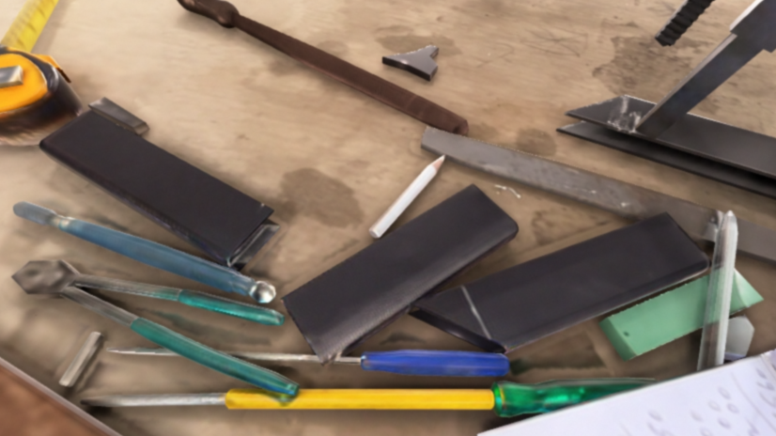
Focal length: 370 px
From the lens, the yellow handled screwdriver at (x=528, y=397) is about 6.3 inches away.
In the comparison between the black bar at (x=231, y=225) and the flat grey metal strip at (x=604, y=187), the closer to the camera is the black bar.
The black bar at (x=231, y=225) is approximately 1.6 inches in width.
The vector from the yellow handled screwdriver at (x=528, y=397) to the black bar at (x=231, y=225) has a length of 6.8 inches.
